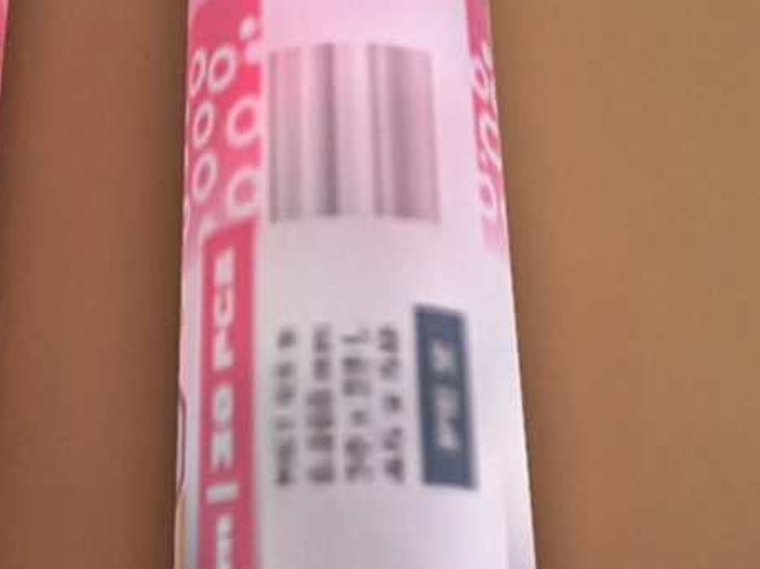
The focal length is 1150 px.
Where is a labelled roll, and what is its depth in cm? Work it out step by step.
Pixel: (384, 345)
Endpoints: (179, 343), (516, 343)
Span in the image = 516 - 179 = 337 px
True span: about 2.8 cm
Distance from the camera = focal length * true span / span in the image = 1150 * 2.8 / 337 = 9.6 cm
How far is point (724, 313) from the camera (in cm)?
11.6
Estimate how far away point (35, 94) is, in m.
0.126
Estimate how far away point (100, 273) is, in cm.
11.8
